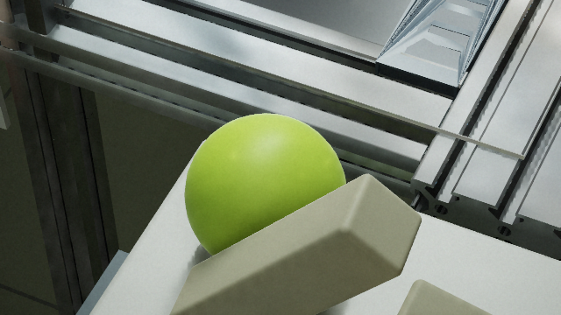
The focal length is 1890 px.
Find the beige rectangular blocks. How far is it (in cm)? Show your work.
Location: (313, 278)
Edges: (272, 223), (320, 312)
Apparent span = sqrt((320 - 272)**2 + (312 - 223)**2) = 101 px
True span ~ 4.1 cm
Depth = focal length * true span / apparent span = 1890 * 4.1 / 101 = 76.7 cm
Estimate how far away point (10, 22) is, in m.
0.902
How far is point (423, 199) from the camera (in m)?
0.854
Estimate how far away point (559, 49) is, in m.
0.880
